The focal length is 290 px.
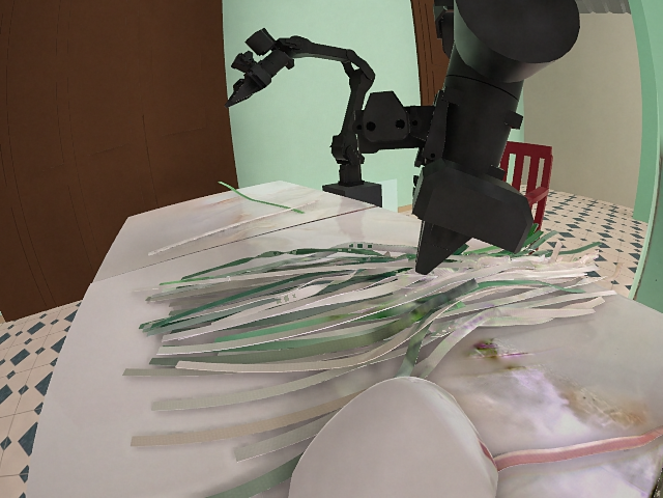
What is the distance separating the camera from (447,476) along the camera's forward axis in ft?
0.342

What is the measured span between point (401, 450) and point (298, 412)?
0.270 feet

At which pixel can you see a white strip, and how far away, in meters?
[250, 277], 0.281 meters

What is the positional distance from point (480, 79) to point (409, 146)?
68mm

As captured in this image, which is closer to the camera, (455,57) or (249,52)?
(455,57)

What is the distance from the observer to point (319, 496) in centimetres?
10.5

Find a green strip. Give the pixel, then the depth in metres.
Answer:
(266, 254), 0.366 metres

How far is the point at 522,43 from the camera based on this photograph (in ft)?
0.260

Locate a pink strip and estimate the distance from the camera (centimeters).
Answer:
(512, 457), 11.8 centimeters

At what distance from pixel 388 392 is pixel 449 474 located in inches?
2.41

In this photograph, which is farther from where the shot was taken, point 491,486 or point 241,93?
point 241,93

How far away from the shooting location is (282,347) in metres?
0.232

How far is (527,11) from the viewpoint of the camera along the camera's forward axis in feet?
0.235

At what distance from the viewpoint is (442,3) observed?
132 millimetres

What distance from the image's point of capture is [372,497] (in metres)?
0.099

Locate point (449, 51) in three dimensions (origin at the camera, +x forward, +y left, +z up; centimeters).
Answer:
(34.8, -17.8, 29.9)

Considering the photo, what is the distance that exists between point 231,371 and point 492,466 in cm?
19.6

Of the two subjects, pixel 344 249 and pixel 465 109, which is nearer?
pixel 465 109

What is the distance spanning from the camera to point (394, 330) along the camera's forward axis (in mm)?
228

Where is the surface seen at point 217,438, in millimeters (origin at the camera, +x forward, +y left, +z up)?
(153, 75, -124)
